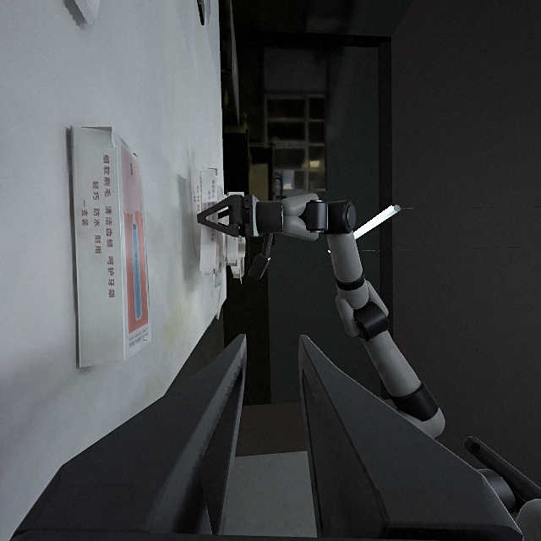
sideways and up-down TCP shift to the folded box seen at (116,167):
4.6 in left; 3.0 in up.
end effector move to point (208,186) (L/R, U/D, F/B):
4.5 in left; 1.7 in up; 13.5 in forward.
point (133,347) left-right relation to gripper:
Left.
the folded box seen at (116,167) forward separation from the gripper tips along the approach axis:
4.0 in.
